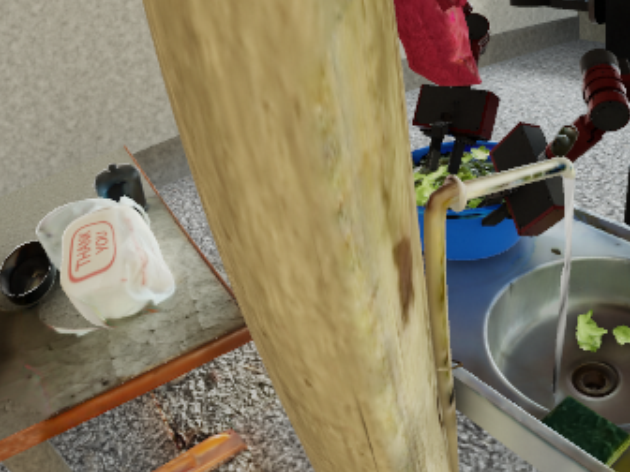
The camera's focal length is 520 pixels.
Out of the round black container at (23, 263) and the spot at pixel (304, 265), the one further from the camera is the round black container at (23, 263).
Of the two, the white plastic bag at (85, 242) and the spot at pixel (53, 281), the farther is the spot at pixel (53, 281).
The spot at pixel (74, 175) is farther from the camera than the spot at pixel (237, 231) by 1.420 m.
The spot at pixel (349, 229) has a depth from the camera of 0.401 m.
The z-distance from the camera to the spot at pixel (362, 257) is 0.417 m.
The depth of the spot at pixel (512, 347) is 0.826 m.
